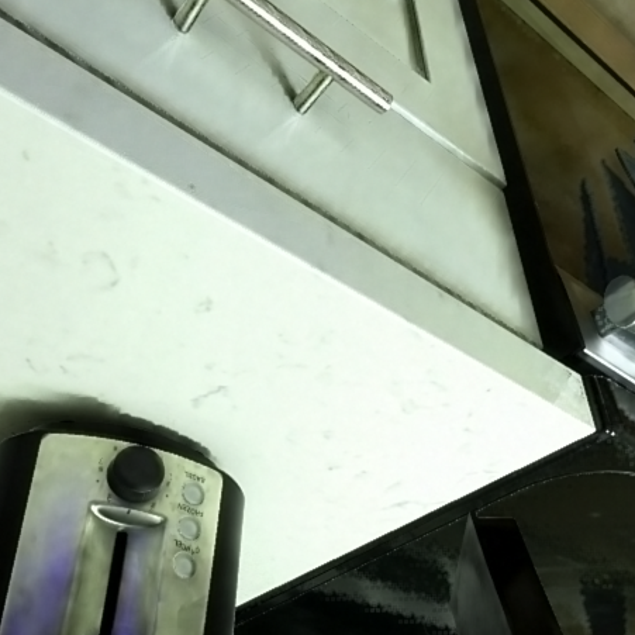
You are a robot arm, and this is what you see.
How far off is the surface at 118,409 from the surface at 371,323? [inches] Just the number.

5.9

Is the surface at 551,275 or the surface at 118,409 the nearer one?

surface at 118,409

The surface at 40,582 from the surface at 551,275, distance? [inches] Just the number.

14.0

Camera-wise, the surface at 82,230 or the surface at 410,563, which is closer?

surface at 82,230

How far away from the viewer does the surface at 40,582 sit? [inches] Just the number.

12.3

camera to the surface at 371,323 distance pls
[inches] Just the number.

13.3

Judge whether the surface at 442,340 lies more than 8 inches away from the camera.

Yes

